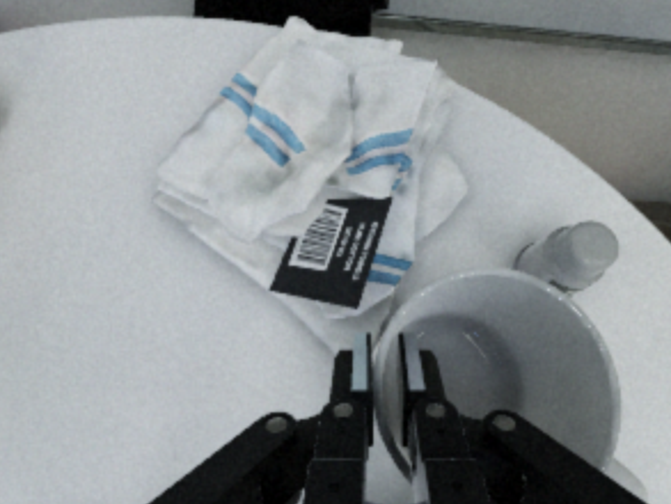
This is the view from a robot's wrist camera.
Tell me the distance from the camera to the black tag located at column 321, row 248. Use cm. Judging by eye, the black tag located at column 321, row 248 is 25.7 centimetres from the camera.
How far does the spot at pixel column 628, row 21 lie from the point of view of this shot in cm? The range from the camera to the spot at pixel column 628, row 21 is 52.8 centimetres.
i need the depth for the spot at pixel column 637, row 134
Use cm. The spot at pixel column 637, row 134 has a depth from the camera of 75.2 centimetres.
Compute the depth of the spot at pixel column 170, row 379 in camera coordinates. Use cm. The distance from the camera to the spot at pixel column 170, row 379 is 27.9 centimetres.
